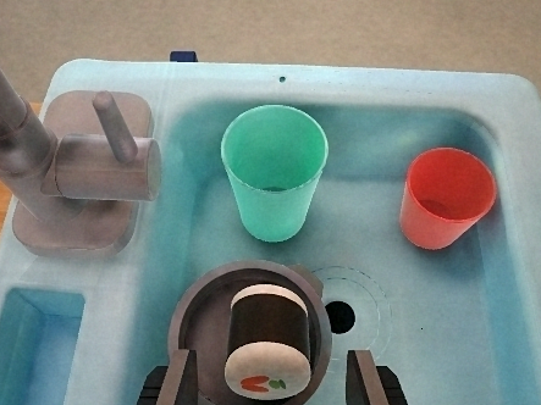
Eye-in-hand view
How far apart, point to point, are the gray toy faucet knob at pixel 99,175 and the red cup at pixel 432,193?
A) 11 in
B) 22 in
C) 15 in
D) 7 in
D
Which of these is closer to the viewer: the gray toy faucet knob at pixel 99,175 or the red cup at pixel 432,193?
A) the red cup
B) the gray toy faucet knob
B
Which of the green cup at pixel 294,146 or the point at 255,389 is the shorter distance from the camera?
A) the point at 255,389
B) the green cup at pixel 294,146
A
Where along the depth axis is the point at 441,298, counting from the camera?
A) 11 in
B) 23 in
A
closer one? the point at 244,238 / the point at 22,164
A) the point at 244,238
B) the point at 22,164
B
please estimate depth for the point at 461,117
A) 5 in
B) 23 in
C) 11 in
C
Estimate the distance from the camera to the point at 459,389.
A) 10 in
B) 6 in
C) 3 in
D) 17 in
A
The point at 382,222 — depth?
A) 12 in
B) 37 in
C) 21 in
A
